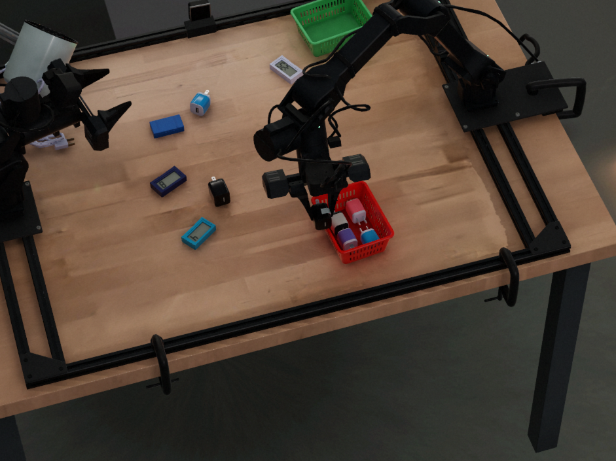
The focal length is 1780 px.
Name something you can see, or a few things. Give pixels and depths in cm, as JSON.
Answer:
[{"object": "green basket", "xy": [317, 40], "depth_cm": 356.3}, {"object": "blue rectangular box", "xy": [155, 127], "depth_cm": 340.8}]

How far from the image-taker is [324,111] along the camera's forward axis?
3.021 m

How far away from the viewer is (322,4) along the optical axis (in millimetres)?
3566

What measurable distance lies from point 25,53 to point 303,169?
0.616 m

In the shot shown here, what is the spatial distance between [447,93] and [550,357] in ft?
1.895

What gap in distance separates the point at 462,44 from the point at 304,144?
14.62 inches

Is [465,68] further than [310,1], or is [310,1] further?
[310,1]

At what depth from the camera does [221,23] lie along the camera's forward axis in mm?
3572

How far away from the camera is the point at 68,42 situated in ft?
10.978

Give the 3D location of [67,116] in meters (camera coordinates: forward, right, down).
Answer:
(3.146, -0.427, -0.202)

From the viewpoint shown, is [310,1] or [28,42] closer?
[28,42]

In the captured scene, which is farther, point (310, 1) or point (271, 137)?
point (310, 1)

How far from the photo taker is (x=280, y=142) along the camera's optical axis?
302.8 centimetres

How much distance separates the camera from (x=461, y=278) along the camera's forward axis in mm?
3187

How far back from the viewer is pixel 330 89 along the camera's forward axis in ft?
9.882

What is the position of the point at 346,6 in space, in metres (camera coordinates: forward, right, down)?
(3.598, 0.078, -0.454)

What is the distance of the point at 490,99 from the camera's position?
3.405m

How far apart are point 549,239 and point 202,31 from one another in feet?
2.785
